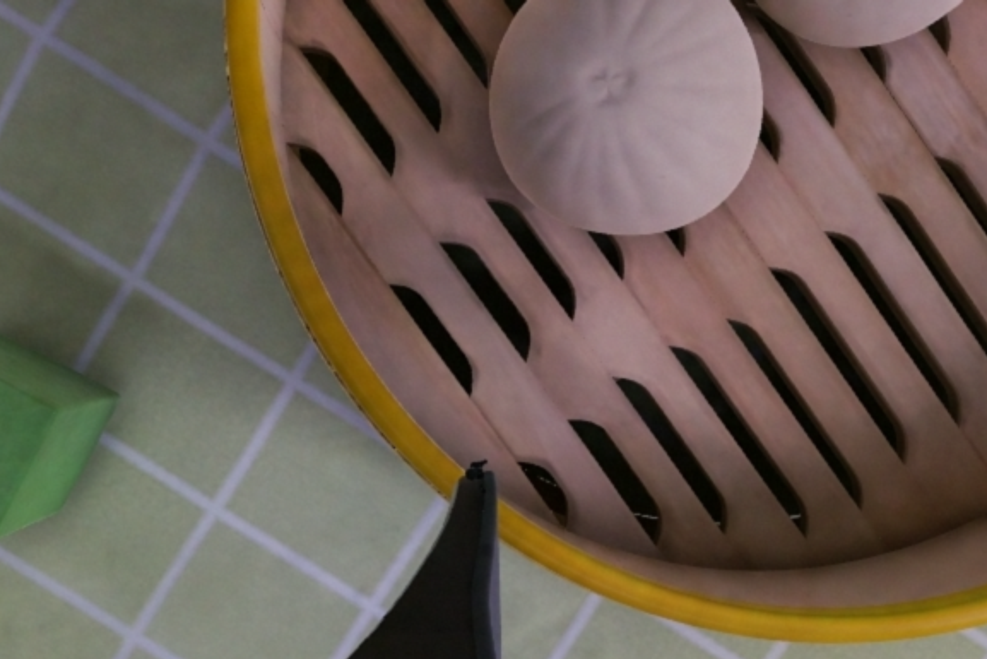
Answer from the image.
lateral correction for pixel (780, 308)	Right
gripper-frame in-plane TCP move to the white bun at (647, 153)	Left by 9 mm, up by 39 mm
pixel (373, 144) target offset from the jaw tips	Left by 61 mm, up by 30 mm, forward by 117 mm
